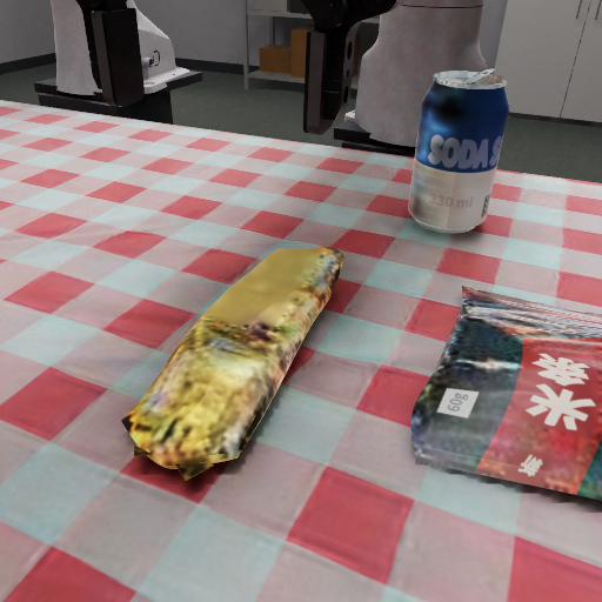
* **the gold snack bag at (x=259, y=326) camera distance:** 30.6 cm
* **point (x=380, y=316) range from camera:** 35.2 cm
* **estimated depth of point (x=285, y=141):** 66.1 cm
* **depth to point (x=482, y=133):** 40.5 cm
